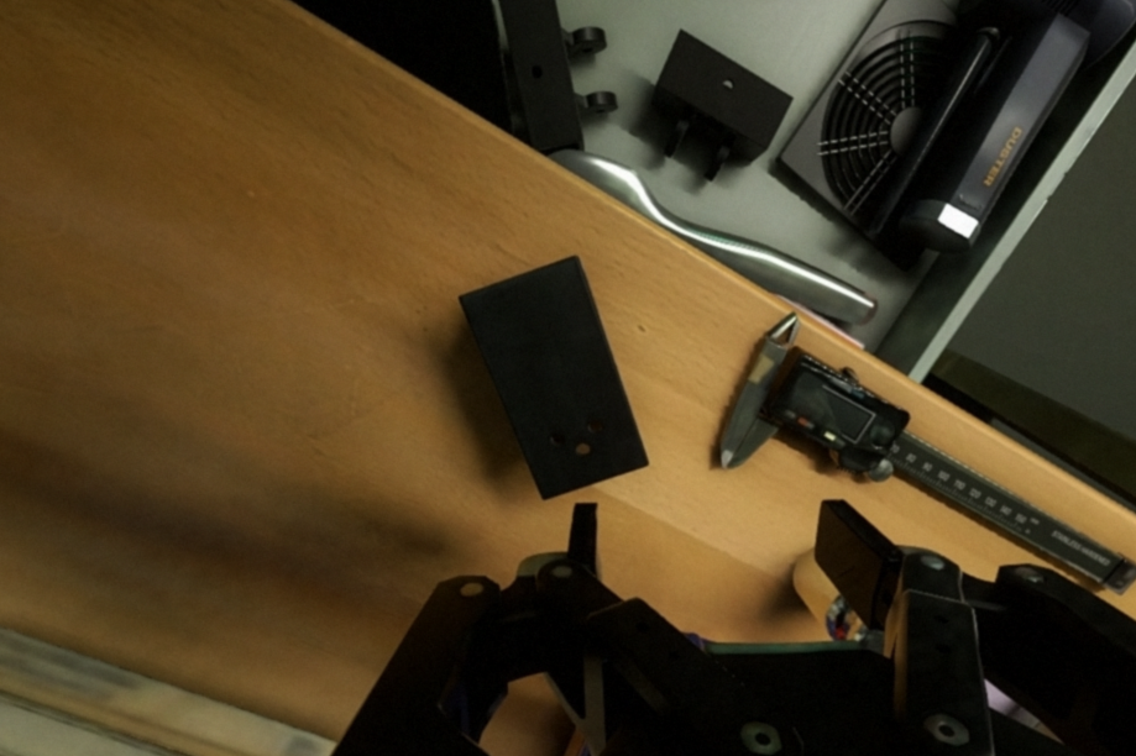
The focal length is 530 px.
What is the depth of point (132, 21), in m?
0.194
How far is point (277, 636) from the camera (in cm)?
27.0
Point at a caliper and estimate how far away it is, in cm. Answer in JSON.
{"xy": [842, 407], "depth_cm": 23.5}
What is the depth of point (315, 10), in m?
0.285
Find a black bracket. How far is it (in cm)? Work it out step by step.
Location: (696, 72)
Edges: (656, 82), (768, 146)
Apparent span = √((768 − 656)² + (146 − 82)²) = 129 px
Actual span ≈ 7.5 cm
Distance from the camera = focal length × actual span ÷ apparent span = 530 × 7.5 ÷ 129 = 30.8 cm
